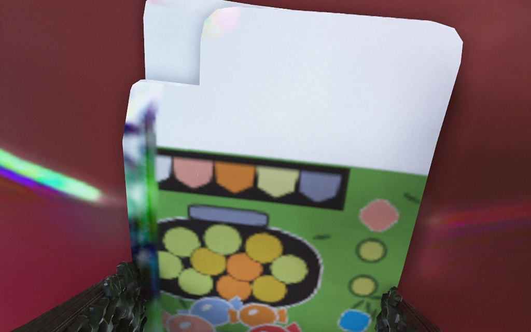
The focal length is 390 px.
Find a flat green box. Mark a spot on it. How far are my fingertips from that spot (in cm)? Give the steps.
Where the fingertips would meet: at (260, 296), depth ≈ 9.6 cm
Flat green box: at (230, 160), depth ≈ 7.6 cm
Forward = object depth - fingertip depth = 7.6 - 9.6 = -2.0 cm
Right of the fingertips ≈ -0.6 cm
Down from the fingertips ≈ -3.4 cm
Total distance = sqrt(forward^2 + right^2 + down^2) = sqrt((-2.0)^2 + (-0.6)^2 + (-3.4)^2) = 4.0 cm
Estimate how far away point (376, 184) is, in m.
0.076
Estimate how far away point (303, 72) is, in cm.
6.7
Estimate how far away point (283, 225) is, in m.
0.082
